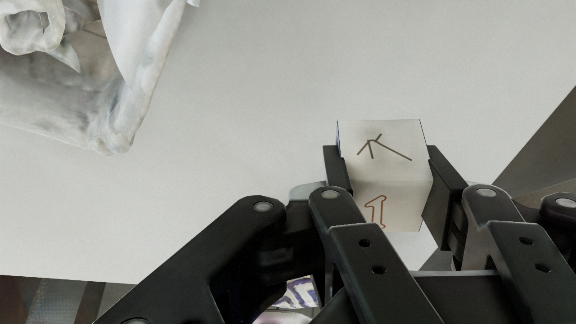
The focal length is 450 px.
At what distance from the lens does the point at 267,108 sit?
1.084 ft

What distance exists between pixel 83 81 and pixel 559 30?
0.969ft

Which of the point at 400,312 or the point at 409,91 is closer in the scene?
the point at 400,312

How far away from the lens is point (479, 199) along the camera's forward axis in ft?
0.39

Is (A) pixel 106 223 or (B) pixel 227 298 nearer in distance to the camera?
(B) pixel 227 298

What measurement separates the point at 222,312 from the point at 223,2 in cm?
21.3

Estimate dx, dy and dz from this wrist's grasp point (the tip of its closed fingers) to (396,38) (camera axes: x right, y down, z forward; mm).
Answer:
(38, -84, 124)

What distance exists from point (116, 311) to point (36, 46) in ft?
0.56

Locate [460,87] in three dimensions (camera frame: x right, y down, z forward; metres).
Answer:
(0.125, -0.054, 0.323)

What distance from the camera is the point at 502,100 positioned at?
33.4 centimetres

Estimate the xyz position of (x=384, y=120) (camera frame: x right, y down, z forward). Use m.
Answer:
(0.035, -0.015, 0.164)

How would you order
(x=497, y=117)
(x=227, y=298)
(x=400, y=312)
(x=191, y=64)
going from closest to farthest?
(x=400, y=312) < (x=227, y=298) < (x=191, y=64) < (x=497, y=117)

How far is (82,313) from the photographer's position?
132.9cm

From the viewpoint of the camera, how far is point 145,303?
8.3cm

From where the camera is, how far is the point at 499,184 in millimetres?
511

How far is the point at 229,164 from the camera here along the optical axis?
1.220 ft

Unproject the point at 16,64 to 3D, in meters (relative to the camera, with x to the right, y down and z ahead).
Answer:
(-0.138, -0.050, 0.227)

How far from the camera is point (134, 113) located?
21.2 cm

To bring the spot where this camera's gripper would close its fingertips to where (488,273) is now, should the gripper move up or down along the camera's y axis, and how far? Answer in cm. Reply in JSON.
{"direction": "down", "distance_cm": 2.0}

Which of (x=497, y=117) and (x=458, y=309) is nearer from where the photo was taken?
(x=458, y=309)

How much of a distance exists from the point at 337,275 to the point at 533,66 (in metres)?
0.28

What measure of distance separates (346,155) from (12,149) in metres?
0.31

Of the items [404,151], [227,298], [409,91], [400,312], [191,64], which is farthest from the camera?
[409,91]

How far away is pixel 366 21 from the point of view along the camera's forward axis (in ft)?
0.93

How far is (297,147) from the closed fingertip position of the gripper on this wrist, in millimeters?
196

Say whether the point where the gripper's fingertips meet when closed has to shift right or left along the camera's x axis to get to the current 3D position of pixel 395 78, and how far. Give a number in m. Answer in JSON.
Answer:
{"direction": "right", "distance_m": 0.043}

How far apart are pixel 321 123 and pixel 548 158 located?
0.31 meters
